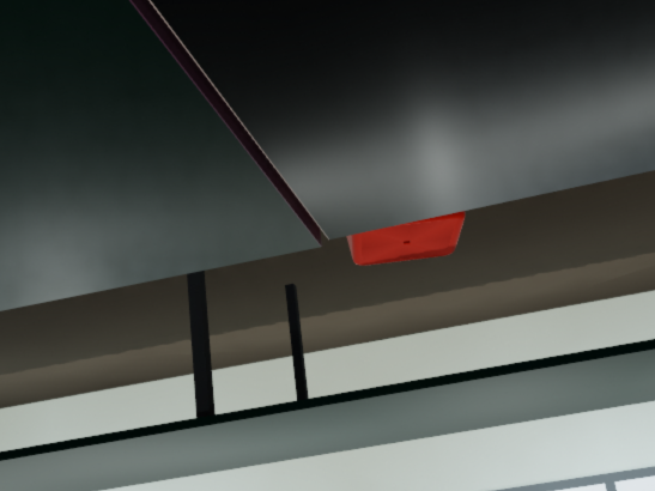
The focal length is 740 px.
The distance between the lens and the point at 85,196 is 29in.
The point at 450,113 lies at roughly 27in from the camera.
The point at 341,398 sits 79in from the camera.
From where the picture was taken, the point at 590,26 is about 23in away.
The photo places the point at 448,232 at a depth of 70in.
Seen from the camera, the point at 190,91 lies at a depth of 24in.
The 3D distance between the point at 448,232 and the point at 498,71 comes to 46in.
